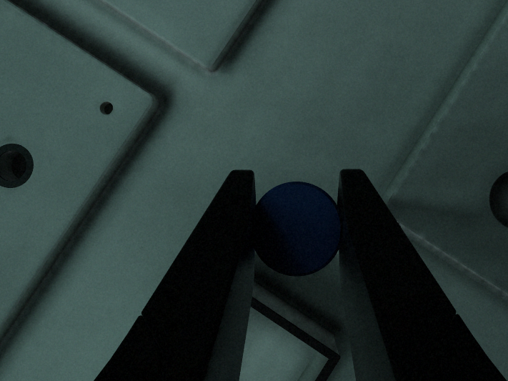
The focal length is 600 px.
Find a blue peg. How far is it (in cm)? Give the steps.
Location: (282, 215)
Edges: (297, 181), (297, 276)
Span in pixels = 276 − 181 = 95 px
Physical span ≈ 1.6 cm
Distance = focal length × physical span ÷ span in pixels = 600 × 1.6 ÷ 95 = 10.1 cm
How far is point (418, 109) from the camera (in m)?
0.186
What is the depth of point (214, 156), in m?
0.184
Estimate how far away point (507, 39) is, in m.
0.174
